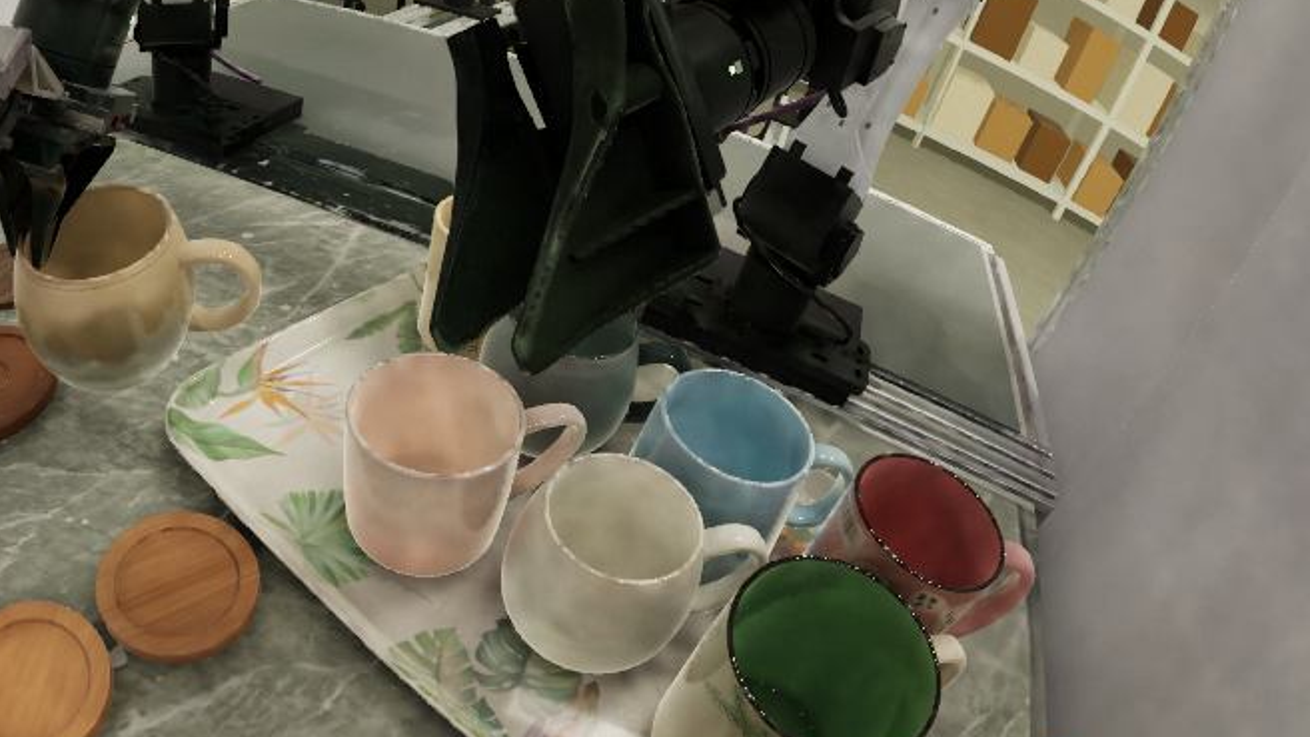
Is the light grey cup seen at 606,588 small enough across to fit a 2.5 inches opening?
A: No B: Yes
A
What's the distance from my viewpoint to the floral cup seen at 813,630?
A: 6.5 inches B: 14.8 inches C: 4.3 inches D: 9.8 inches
B
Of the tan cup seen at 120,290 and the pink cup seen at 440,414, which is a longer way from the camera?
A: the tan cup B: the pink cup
B
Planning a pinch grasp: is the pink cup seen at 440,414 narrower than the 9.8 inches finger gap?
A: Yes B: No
A
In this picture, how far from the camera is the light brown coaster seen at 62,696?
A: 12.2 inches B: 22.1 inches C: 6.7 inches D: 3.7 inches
A
